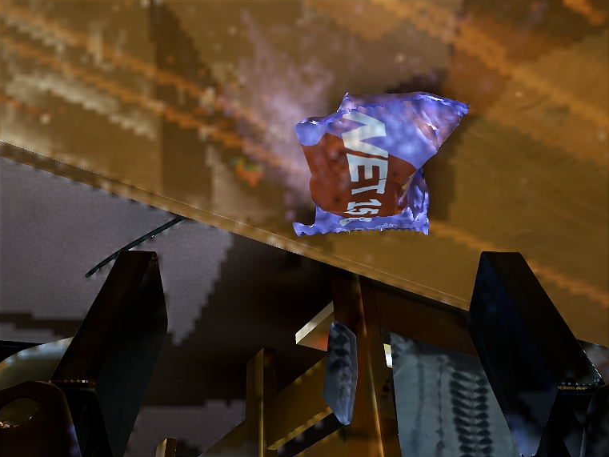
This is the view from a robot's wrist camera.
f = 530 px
camera-to-purple snack wrapper at x=364, y=178 distance: 0.15 m
depth at the spot at pixel x=357, y=306: 1.33 m
farther from viewpoint the spot at pixel x=569, y=340 vs the spot at pixel x=456, y=322: the spot at pixel x=456, y=322
the spot at pixel x=286, y=298 depth beyond the spot at pixel x=520, y=390: 1.44 m
